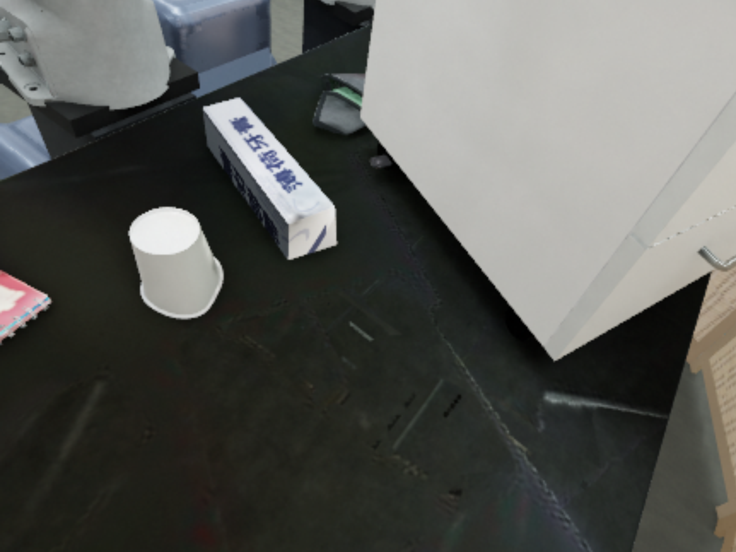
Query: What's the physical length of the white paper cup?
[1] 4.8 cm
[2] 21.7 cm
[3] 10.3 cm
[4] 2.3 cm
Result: 3
